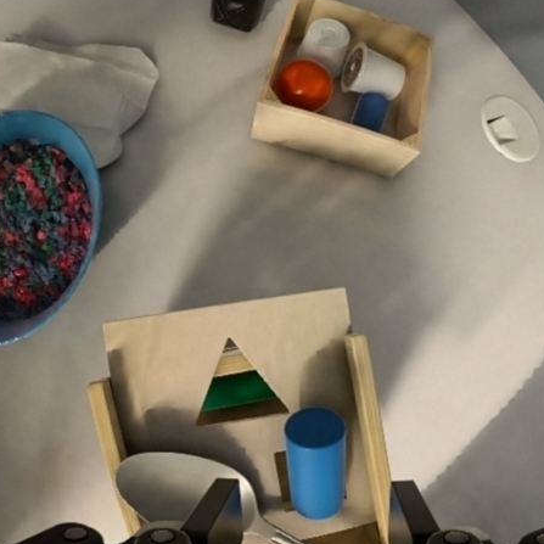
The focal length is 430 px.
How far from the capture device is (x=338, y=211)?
36.3 cm

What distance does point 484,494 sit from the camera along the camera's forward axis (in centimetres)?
34.0

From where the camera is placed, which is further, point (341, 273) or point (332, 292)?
point (341, 273)

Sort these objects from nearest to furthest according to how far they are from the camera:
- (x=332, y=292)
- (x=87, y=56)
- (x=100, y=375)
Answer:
(x=332, y=292)
(x=100, y=375)
(x=87, y=56)

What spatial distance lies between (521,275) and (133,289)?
0.37 metres

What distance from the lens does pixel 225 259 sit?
346mm

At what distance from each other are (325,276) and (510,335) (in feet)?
0.64

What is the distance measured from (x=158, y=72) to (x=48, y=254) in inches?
7.61

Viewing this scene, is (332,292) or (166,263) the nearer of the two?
(332,292)

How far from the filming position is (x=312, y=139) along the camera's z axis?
1.118 ft

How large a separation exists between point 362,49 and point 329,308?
254 mm

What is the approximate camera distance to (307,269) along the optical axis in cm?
35.2

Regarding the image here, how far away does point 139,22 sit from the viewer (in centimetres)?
37.0

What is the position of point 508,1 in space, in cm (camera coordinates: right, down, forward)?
(25.1, -31.7, 36.3)

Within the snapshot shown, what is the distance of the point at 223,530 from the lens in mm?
93

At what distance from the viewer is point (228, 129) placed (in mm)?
363

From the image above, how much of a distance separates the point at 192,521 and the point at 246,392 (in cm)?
20.6

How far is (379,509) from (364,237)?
0.23 m

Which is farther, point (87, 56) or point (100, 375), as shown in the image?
point (87, 56)

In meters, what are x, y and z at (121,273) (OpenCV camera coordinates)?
(-0.124, -0.001, 0.335)

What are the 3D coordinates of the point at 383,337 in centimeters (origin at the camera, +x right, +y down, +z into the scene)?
(9.5, 5.6, 35.1)

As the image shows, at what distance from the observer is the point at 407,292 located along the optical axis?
35.9 centimetres

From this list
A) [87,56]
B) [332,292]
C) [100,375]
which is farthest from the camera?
[87,56]
